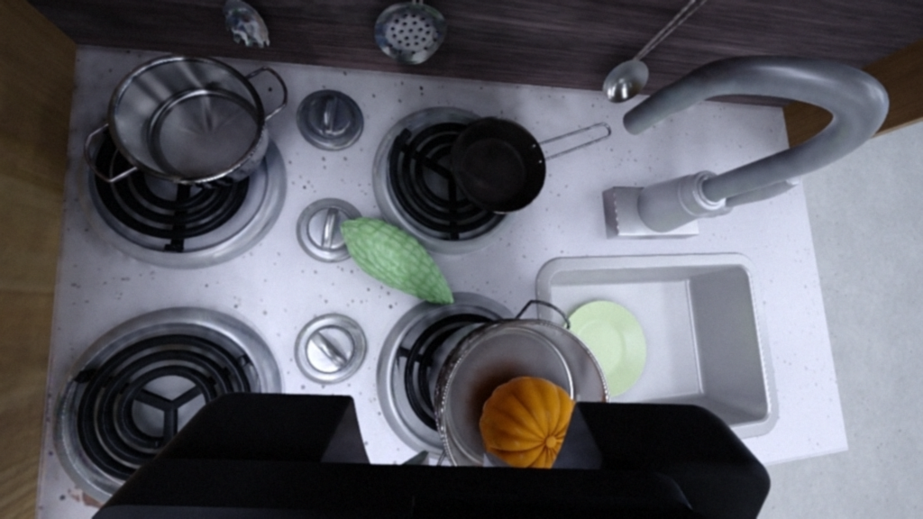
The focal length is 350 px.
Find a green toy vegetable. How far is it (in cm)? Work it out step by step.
Position in the image: (374, 254)
Endpoints: (340, 228), (449, 288)
Apparent size = √((449 - 340)² + (288 - 228)²) = 124 px
True size ≈ 9.1 cm
Distance = focal length · true size / apparent size = 350 · 9.1 / 124 = 25.7 cm
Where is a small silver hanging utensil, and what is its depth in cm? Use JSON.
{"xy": [249, 31], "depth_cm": 23.7}
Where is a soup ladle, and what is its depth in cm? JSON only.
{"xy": [633, 73], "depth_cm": 29.5}
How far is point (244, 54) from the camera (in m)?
0.28
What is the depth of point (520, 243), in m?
0.31
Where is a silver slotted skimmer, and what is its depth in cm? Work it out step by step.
Position in the image: (439, 22)
Endpoints: (382, 11), (437, 49)
Apparent size = √((437 - 382)² + (49 - 11)²) = 67 px
True size ≈ 4.7 cm
Distance = focal length · true size / apparent size = 350 · 4.7 / 67 = 24.6 cm
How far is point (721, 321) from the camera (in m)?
0.39
